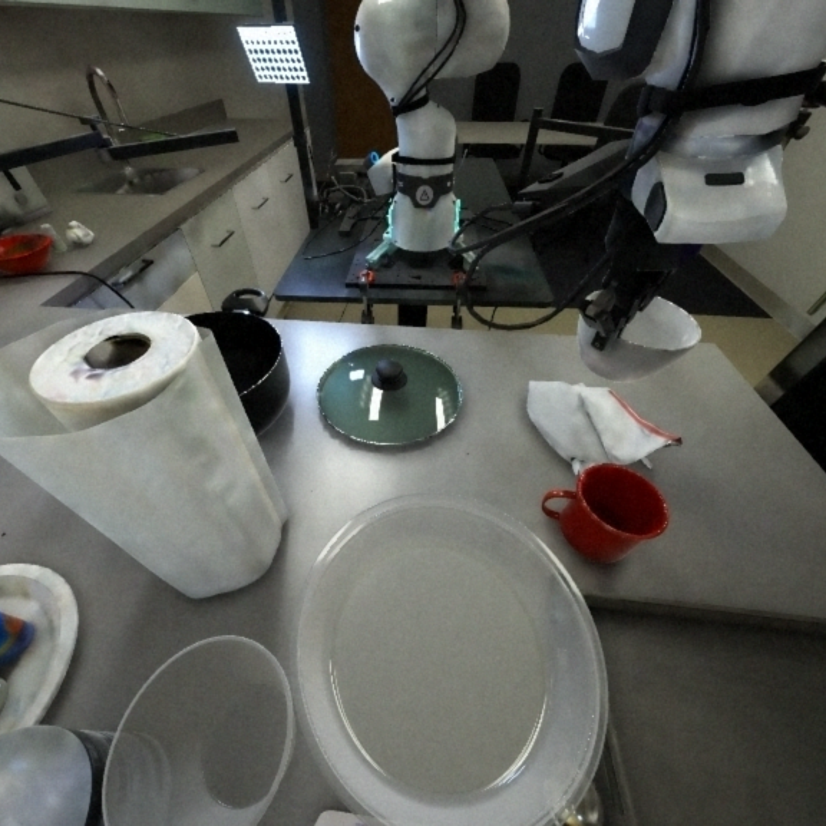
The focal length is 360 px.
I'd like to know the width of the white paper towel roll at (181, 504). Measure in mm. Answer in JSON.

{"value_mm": 156}

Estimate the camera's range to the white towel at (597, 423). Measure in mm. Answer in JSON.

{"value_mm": 532}

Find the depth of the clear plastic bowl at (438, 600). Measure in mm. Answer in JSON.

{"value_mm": 379}

